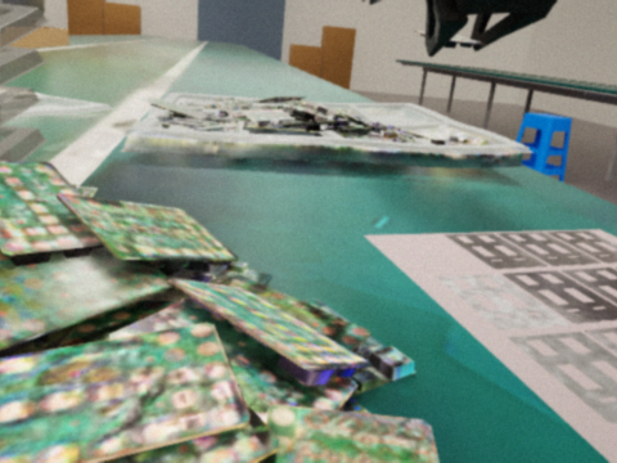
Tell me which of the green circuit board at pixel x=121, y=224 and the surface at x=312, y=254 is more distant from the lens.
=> That's the surface at x=312, y=254.
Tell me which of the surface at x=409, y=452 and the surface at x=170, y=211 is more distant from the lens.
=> That's the surface at x=170, y=211.
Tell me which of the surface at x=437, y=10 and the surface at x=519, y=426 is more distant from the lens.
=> That's the surface at x=437, y=10.
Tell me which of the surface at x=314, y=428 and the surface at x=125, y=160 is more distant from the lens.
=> That's the surface at x=125, y=160.
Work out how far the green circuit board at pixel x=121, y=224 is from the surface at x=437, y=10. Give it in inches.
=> Looks like 11.4 inches.
